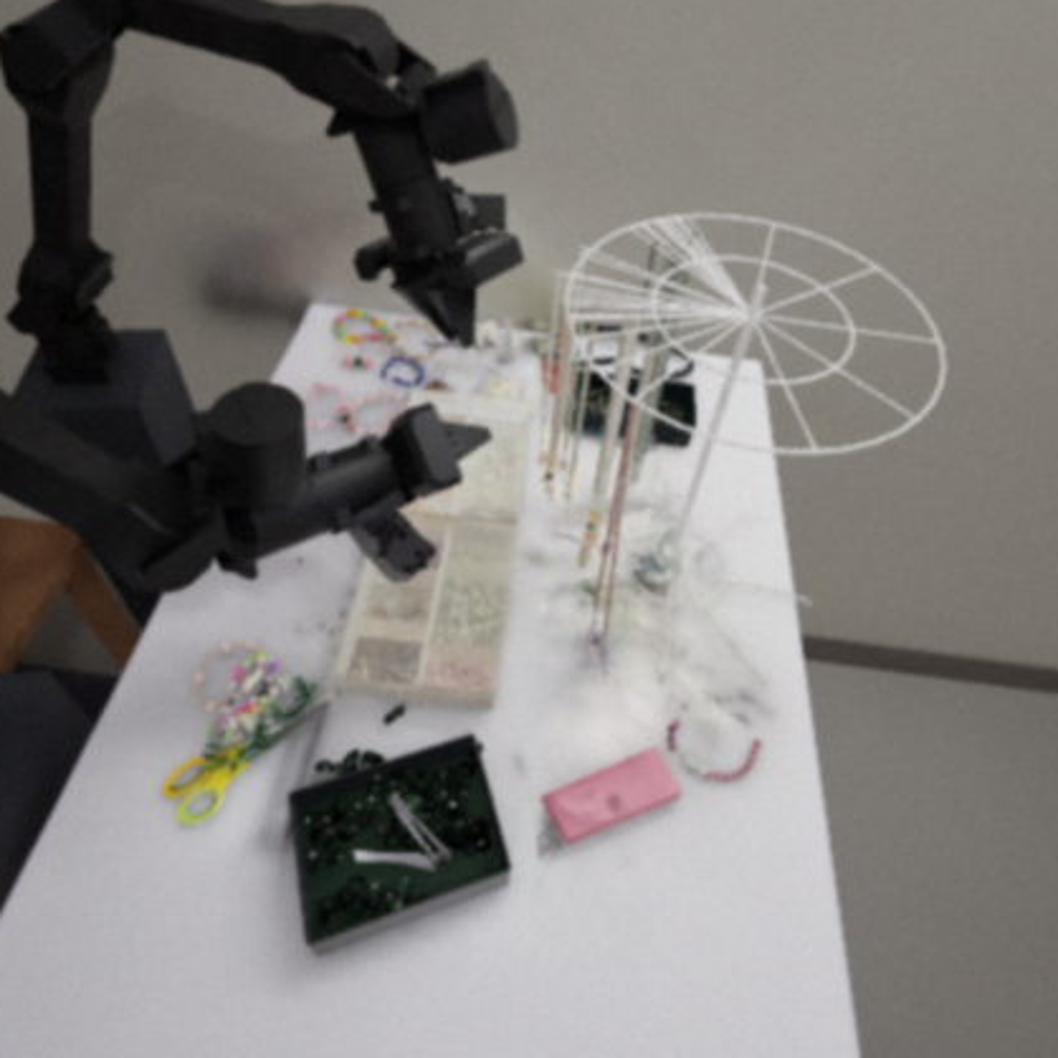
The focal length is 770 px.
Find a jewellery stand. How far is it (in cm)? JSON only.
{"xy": [659, 568], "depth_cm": 74.5}
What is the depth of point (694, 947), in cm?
54.7
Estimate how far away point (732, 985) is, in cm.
53.4
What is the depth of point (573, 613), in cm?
72.4
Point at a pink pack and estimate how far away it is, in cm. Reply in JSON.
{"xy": [618, 793], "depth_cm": 59.7}
